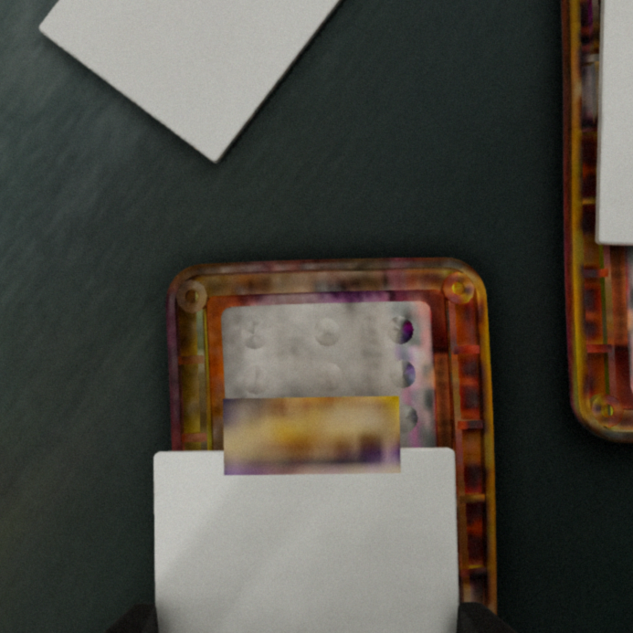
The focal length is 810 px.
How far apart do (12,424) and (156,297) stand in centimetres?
3.5

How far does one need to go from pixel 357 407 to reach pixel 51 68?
0.09 m

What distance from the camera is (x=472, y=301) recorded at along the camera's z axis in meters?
0.14

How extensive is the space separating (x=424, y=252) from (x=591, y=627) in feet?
0.24

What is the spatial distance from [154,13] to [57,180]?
3.5cm

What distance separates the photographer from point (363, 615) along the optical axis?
110 millimetres

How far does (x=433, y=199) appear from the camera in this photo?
0.15 meters

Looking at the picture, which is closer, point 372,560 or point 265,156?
point 372,560

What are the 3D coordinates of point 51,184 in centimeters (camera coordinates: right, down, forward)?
(-4.9, -2.4, 14.8)

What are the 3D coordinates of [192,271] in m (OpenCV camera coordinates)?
(-0.021, -0.008, 0.139)

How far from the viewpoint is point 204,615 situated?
0.360 ft

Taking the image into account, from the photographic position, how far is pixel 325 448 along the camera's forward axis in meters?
0.11

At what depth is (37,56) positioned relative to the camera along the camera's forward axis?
0.490 feet

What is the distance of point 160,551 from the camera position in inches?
4.33

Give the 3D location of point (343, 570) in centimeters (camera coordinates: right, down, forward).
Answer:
(0.4, 3.5, 11.1)

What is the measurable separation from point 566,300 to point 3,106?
0.354 feet

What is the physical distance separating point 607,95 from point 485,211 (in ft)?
0.09

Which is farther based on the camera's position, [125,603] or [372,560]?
[125,603]

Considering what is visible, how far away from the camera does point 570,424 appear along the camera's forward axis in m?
0.15

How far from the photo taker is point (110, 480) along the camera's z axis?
0.15 m

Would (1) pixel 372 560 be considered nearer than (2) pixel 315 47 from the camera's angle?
Yes
